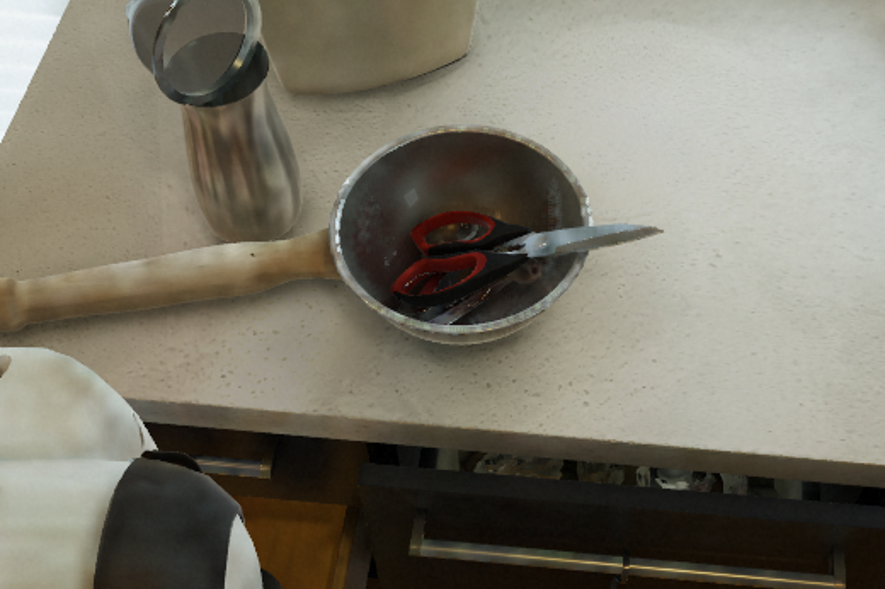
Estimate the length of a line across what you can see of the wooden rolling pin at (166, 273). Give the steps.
Real size: about 3.8 cm
Edges: (163, 255), (171, 304)
Size in pixels = sqrt((171 - 163)^2 + (304 - 255)^2) = 50 px
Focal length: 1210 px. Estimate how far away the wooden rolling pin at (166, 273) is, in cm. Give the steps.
Depth = focal length * real size / size in pixels = 1210 * 3.8 / 50 = 92.0 cm
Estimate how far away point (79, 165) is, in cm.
104.5
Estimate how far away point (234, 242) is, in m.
0.99
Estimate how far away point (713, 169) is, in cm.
105.4
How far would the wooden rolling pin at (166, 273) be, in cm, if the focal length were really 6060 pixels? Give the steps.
Depth = focal length * real size / size in pixels = 6060 * 3.8 / 50 = 460.6 cm
